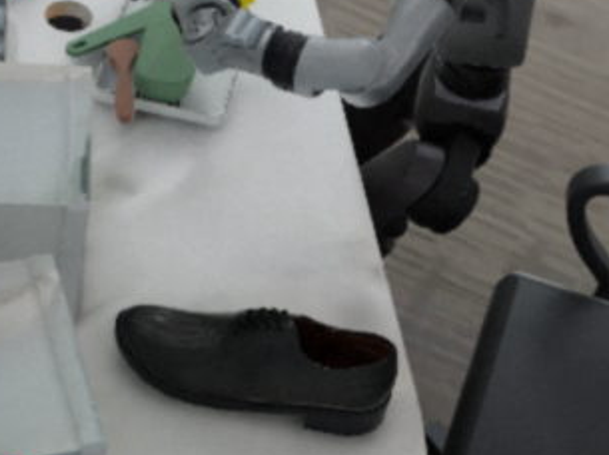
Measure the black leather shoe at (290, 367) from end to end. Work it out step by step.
True span ≈ 29.3 cm
Edge pixels: (114, 330), (390, 389)
Apparent span = √((390 − 114)² + (389 − 330)²) = 282 px
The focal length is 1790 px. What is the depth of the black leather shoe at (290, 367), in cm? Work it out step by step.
Distance = focal length × true span ÷ apparent span = 1790 × 29.3 ÷ 282 = 186.0 cm
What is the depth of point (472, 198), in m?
2.24
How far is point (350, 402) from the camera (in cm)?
182.4
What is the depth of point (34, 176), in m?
1.78
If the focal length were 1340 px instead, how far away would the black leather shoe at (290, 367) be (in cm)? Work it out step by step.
Distance = focal length × true span ÷ apparent span = 1340 × 29.3 ÷ 282 = 139.2 cm
